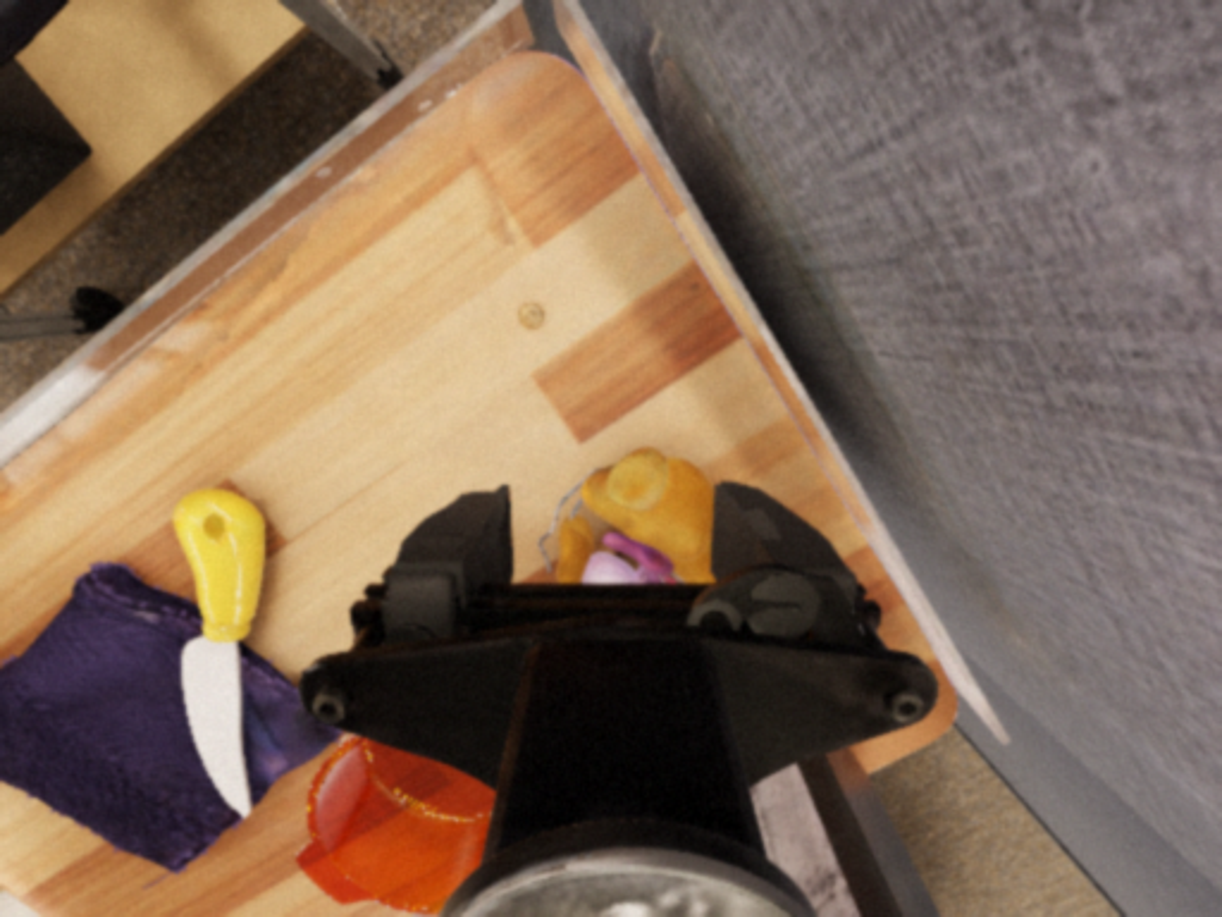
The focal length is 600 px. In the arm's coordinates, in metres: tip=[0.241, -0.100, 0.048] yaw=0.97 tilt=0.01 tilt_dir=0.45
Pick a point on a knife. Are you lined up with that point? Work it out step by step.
Knife: at (235, 533)
Spot straight below the gripper: (612, 490)
Offset right in the picture ~ -0.125 m
Offset up in the picture ~ -0.020 m
Picture right, in the arm's axes = (cos(yaw), sin(yaw)) = (cos(0.97), sin(0.97)) = (0.565, 0.825)
Picture up, in the arm's axes = (-sin(yaw), cos(yaw)) = (-0.825, 0.565)
Move = offset right * picture right + offset up * picture up = -0.125 * (0.565, 0.825) + (-0.020) * (-0.825, 0.565) = (-0.054, -0.114) m
New position = tip + move = (0.241, -0.100) + (-0.054, -0.114) = (0.187, -0.214) m
Length of the move = sqrt((-0.054)**2 + (-0.114)**2) = 0.126 m
Lined up (within 0.02 m)? 0.126 >= 0.02, so no
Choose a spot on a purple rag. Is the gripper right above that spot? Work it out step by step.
Purple rag: at (106, 648)
Spot straight below the gripper: (612, 490)
Offset right in the picture ~ -0.184 m
Offset up in the picture ~ -0.068 m
Picture right, in the arm's axes = (cos(yaw), sin(yaw)) = (cos(0.97), sin(0.97)) = (0.565, 0.825)
Picture up, in the arm's axes = (-sin(yaw), cos(yaw)) = (-0.825, 0.565)
Move = offset right * picture right + offset up * picture up = -0.184 * (0.565, 0.825) + (-0.068) * (-0.825, 0.565) = (-0.048, -0.190) m
New position = tip + move = (0.241, -0.100) + (-0.048, -0.190) = (0.193, -0.290) m
Length of the move = sqrt((-0.048)**2 + (-0.190)**2) = 0.196 m
Lined up (within 0.02 m)? 0.196 >= 0.02, so no
